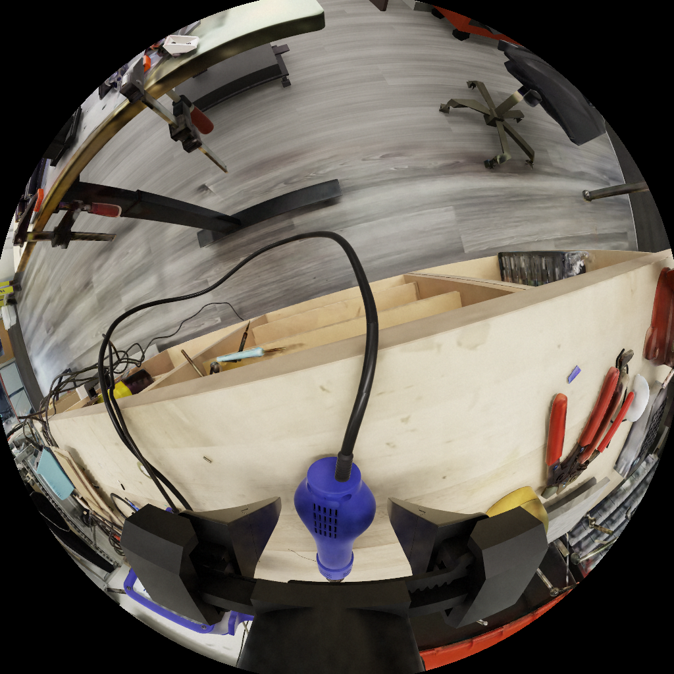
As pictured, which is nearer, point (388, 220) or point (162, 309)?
point (388, 220)

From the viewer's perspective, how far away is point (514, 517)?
6.2 centimetres

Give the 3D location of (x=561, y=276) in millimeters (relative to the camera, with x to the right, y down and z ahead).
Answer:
(688, -187, 483)

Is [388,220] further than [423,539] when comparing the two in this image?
Yes

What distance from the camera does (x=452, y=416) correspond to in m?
0.135

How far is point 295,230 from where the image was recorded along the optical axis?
96.5cm

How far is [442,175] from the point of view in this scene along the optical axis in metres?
0.854

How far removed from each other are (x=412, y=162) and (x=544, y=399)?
3.682 ft

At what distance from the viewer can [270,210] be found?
0.861m

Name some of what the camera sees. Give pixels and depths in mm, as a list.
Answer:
- red handled pliers [557,419]: 122 mm
- blue hot air gun [324,493]: 111 mm
- black cable [353,429]: 110 mm

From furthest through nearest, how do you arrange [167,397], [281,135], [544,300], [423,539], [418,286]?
[281,135], [418,286], [167,397], [544,300], [423,539]

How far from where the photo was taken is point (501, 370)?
0.125 metres

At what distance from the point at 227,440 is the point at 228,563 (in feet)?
0.307

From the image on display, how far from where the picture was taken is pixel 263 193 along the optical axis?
3.006 ft

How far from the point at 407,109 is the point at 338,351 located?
1329mm

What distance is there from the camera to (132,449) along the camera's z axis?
14.3 centimetres

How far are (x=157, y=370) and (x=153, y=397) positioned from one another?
1.028m

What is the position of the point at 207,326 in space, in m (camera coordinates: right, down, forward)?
(-0.668, -0.056, 1.106)
